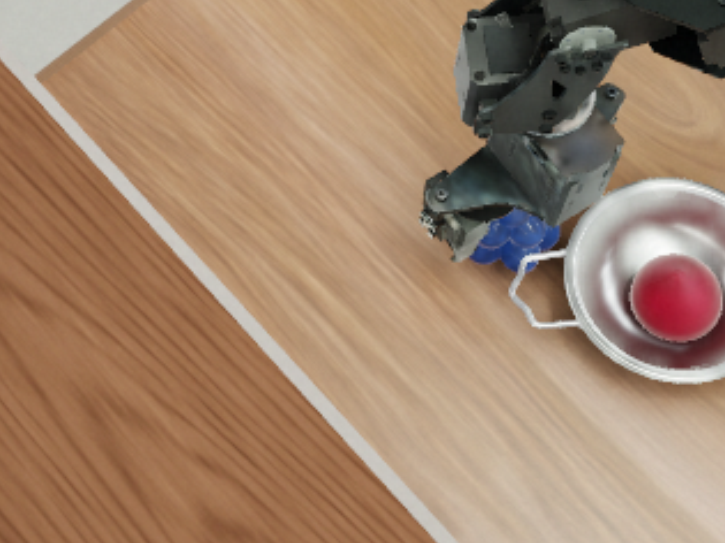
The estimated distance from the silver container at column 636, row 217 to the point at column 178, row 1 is 25.6 cm.
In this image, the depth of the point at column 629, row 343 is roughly 68.5 cm.
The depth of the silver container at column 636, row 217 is 70.1 cm.
